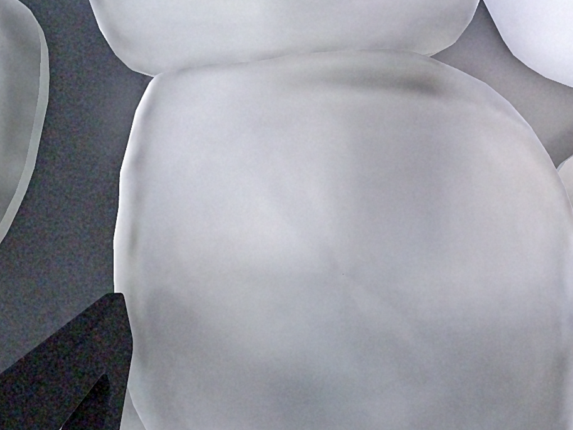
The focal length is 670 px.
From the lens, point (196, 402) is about 131 mm away.
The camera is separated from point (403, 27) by 134 mm.
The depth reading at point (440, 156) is 125 mm.
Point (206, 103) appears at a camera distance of 135 mm.
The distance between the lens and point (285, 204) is 128 mm.
